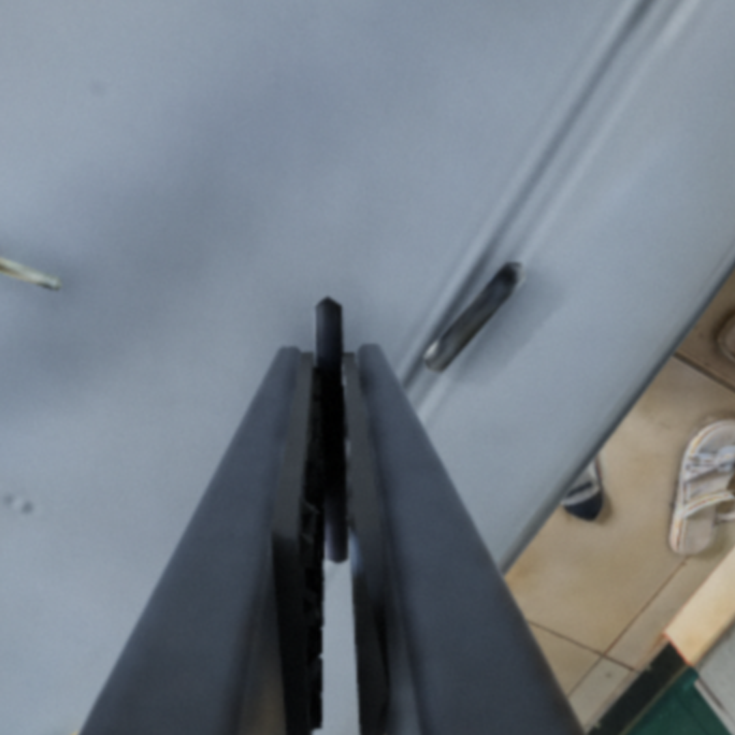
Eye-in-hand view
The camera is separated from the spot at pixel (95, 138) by 10.5 cm.
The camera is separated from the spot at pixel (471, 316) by 11.7 cm.
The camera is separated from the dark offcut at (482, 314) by 11.7 cm.
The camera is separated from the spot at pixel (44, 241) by 11.0 cm.
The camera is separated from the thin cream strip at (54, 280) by 11.0 cm.
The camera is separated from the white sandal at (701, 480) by 92.6 cm.
